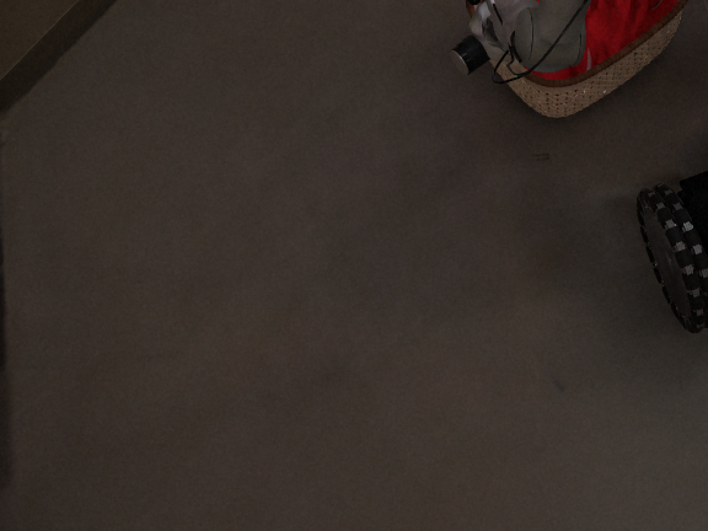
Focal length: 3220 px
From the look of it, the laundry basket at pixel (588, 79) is 4.4 m from the camera.
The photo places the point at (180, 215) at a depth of 4.5 m.
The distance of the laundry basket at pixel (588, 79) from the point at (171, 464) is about 0.8 m.
